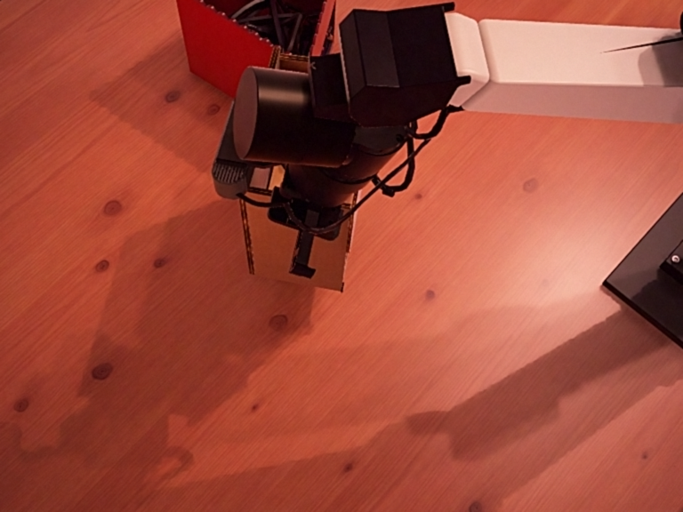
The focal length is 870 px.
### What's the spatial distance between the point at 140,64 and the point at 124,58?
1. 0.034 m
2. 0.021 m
2. 0.021 m

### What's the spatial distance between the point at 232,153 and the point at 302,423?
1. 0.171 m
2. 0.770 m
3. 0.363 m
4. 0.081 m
3. 0.363 m

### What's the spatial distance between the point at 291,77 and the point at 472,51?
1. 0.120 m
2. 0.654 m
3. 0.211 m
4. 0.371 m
1. 0.120 m

